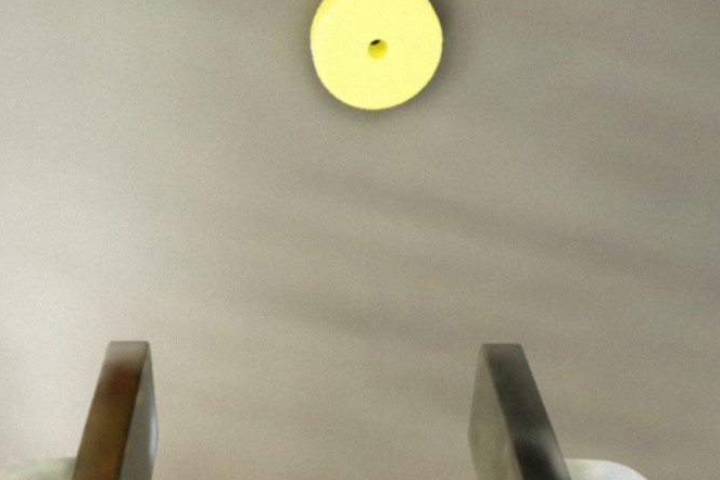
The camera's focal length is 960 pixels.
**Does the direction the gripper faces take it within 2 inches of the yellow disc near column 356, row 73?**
Yes.

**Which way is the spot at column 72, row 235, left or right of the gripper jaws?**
The answer is left.

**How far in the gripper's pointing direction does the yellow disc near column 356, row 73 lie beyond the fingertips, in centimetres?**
Approx. 11.2 centimetres.

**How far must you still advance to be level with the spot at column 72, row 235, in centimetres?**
12.1 centimetres more.

